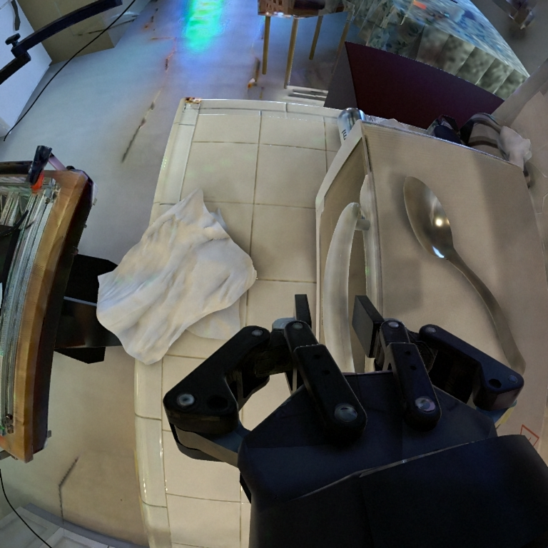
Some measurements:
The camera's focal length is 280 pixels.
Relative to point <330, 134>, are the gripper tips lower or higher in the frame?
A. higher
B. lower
B.
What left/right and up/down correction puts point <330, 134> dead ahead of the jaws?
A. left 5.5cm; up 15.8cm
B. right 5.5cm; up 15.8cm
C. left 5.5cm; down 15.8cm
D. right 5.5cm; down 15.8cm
B.
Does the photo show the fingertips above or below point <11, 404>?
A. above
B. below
A.
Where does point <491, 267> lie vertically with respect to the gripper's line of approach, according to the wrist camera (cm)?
up 1.7cm
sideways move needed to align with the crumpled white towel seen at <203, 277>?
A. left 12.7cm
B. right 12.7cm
A.
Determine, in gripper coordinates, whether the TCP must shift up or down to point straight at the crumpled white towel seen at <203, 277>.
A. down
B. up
A.
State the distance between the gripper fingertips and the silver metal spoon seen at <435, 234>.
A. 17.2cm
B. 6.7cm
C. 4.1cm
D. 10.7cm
D.
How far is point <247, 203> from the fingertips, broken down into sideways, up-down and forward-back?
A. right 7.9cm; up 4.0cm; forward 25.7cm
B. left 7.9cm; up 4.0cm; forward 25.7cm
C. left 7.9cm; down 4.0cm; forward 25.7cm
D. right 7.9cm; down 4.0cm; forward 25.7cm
B.
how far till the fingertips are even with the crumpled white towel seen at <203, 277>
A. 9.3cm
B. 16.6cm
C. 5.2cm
B.
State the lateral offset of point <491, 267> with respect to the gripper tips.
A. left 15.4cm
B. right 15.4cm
B.
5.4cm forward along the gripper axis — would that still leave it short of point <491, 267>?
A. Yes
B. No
B.
